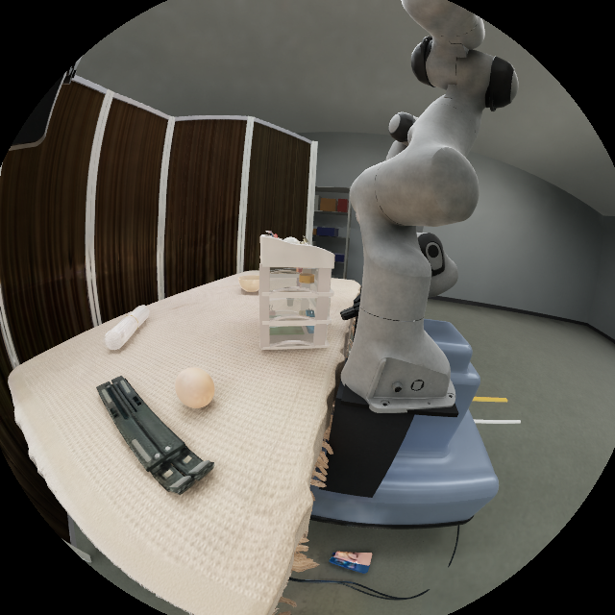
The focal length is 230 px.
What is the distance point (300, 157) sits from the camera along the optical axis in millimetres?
1483

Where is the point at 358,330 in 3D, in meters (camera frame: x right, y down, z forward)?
(0.083, 0.037, 0.370)

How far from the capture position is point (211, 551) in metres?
0.12

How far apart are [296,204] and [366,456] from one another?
1.62 metres

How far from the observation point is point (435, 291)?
0.55m

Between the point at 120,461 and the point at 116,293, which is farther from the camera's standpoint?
the point at 116,293

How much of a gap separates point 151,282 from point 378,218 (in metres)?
1.36

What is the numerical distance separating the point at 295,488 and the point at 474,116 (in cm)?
61.7

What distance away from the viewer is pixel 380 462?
0.39 meters

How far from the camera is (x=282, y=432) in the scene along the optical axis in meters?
0.28

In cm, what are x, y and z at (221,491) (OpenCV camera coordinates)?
(-9.3, 19.9, 18.5)

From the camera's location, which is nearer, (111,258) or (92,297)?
(92,297)

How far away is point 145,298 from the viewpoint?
45.64 inches

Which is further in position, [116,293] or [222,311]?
[116,293]

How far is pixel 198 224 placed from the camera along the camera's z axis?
1.23 meters

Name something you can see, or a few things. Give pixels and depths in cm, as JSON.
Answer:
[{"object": "snack pack", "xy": [361, 562], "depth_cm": 43.1}, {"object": "pinkish beige egg", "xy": [202, 385], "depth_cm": 29.0}, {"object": "long black folded laptop stand", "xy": [133, 413], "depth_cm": 24.7}, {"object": "white drawer organizer", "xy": [287, 314], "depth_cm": 49.2}]

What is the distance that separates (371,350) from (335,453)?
0.24 metres

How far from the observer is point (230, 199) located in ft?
4.06
